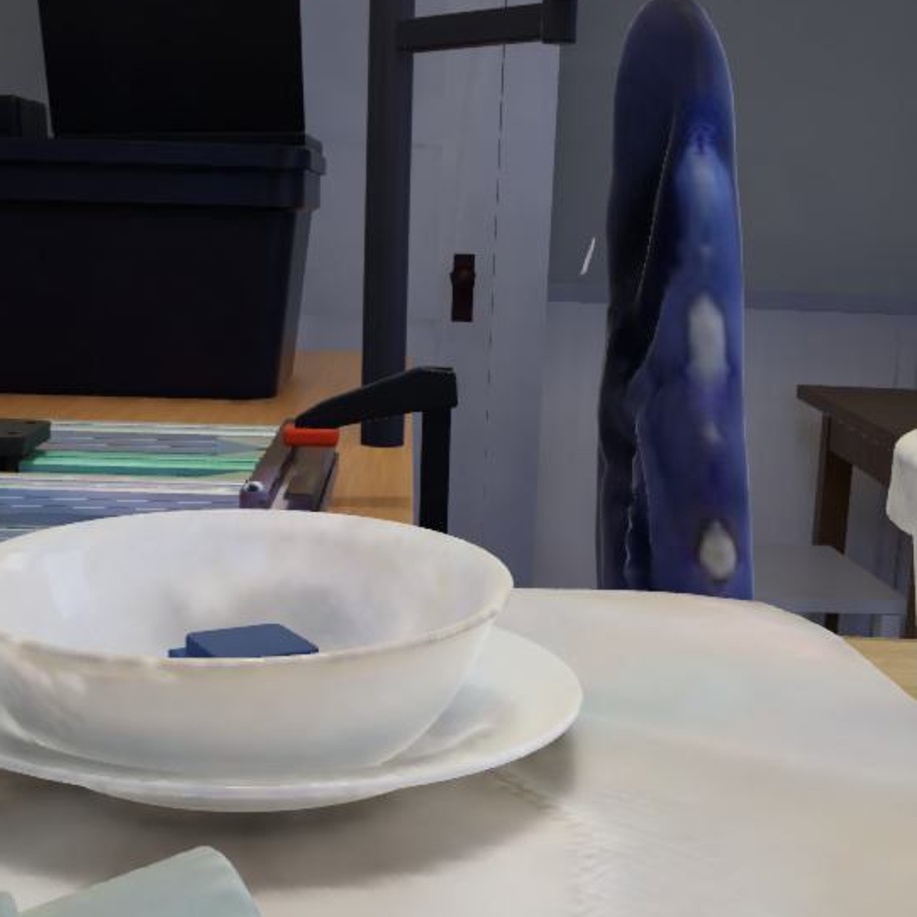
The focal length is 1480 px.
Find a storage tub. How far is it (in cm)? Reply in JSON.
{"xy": [173, 294], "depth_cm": 137.9}
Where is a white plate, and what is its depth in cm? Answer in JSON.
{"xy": [516, 717], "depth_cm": 36.0}
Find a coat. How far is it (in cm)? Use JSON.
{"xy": [651, 497], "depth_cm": 70.5}
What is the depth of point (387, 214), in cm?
112.7
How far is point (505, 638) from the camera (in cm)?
42.5
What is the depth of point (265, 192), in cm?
134.7
